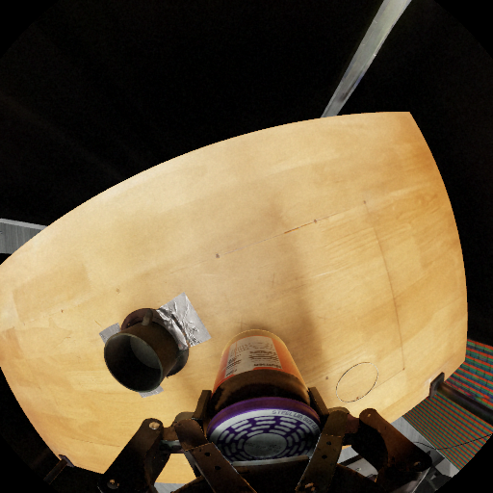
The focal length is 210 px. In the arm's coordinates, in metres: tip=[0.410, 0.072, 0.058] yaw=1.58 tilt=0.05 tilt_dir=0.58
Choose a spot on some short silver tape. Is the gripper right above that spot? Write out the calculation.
Short silver tape: pixel (183, 322)
Where the gripper would land: (254, 355)
Gap right in the picture ≈ -0.090 m
Gap up in the picture ≈ 0.020 m
Picture right, in the arm's axes = (cos(yaw), sin(yaw)) = (cos(1.58), sin(1.58)) = (-0.009, 1.000)
Picture up, in the arm's axes = (-sin(yaw), cos(yaw)) = (-1.000, -0.009)
Move = gap right * picture right + gap up * picture up = -0.090 * (-0.009, 1.000) + 0.020 * (-1.000, -0.009) = (-0.019, -0.090) m
Target = tip + move = (0.410, 0.072) + (-0.019, -0.090) = (0.391, -0.018) m
Length of the move = sqrt((-0.019)^2 + (-0.090)^2) = 0.092 m
Lined up (within 0.02 m)? 0.092 >= 0.02, so no
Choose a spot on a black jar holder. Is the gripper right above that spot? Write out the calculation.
Black jar holder: pixel (142, 346)
Where the gripper would land: (254, 355)
Gap right in the picture ≈ -0.154 m
Gap up in the picture ≈ -0.022 m (as if seen from straight overhead; perspective puts the point's pixel above the landing spot)
Picture right, in the arm's axes = (cos(yaw), sin(yaw)) = (cos(1.58), sin(1.58)) = (-0.009, 1.000)
Picture up, in the arm's axes = (-sin(yaw), cos(yaw)) = (-1.000, -0.009)
Move = gap right * picture right + gap up * picture up = -0.154 * (-0.009, 1.000) + (-0.022) * (-1.000, -0.009) = (0.023, -0.154) m
Target = tip + move = (0.410, 0.072) + (0.023, -0.154) = (0.433, -0.082) m
Length of the move = sqrt(0.023^2 + (-0.154)^2) = 0.156 m
Lined up (within 0.02 m)? 0.156 >= 0.02, so no
